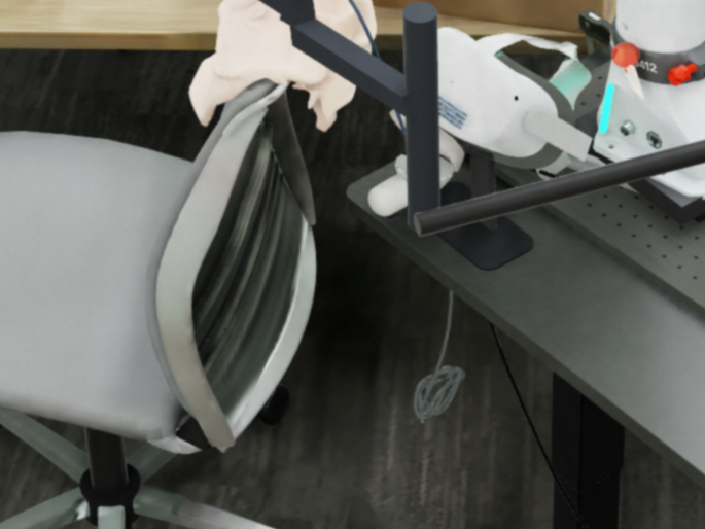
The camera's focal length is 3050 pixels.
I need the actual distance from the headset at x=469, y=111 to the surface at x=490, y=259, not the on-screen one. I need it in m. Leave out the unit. 0.20
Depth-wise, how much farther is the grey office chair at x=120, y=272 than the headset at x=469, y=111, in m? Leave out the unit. 0.52
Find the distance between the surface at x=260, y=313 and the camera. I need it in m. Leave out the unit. 3.84
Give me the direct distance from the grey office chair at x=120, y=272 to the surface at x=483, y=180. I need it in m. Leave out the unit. 0.61
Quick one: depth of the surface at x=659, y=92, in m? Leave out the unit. 3.50
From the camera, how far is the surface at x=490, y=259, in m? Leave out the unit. 3.52
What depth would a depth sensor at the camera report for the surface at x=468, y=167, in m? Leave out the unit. 3.65
